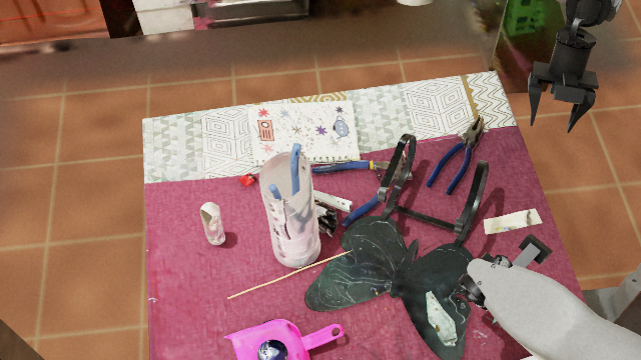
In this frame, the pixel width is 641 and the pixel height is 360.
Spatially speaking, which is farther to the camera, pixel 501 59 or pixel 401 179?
pixel 501 59

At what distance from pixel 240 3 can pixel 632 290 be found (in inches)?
64.61

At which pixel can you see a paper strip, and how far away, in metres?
[534,219], 1.371 metres

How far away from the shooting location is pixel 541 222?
136.8 cm

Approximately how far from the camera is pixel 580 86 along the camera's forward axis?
3.769 ft

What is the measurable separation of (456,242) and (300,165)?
1.160 feet

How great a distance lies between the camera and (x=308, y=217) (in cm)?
122.0

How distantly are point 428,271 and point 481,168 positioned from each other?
215 mm

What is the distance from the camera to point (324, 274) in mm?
1316

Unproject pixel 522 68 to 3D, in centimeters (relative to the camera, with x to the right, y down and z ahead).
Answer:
(66.8, -36.9, 235.8)

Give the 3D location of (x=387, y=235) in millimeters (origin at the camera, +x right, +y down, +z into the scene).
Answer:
(127, 106, 1357)

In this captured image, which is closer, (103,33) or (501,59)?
(501,59)

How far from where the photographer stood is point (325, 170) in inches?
56.10

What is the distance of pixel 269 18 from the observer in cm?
266.1

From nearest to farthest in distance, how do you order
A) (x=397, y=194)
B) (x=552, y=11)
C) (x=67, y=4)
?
(x=397, y=194) < (x=552, y=11) < (x=67, y=4)

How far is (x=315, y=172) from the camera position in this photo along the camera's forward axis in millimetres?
1425

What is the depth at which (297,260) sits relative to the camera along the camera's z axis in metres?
1.30

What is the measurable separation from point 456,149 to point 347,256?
0.33 metres
